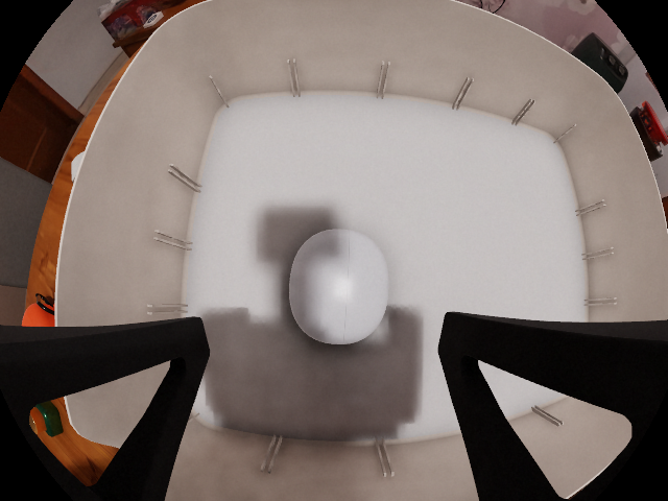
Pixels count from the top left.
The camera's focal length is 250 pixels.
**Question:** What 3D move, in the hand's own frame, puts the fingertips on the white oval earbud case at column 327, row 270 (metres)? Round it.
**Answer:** right 0.00 m, then up 0.01 m, then forward 0.04 m

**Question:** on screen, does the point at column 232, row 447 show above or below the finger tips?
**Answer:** below

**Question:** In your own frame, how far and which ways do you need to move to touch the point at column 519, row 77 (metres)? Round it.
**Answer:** right 0.13 m, then up 0.13 m, then forward 0.07 m

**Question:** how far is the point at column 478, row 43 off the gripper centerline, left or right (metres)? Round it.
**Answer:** right 0.09 m

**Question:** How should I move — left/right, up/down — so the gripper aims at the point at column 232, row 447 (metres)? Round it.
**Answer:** left 0.05 m, then down 0.09 m

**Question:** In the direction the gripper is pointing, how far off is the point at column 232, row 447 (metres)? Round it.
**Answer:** 0.01 m

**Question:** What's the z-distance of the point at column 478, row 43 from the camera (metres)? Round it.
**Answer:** 0.09 m

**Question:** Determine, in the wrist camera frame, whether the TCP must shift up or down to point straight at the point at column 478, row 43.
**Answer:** up

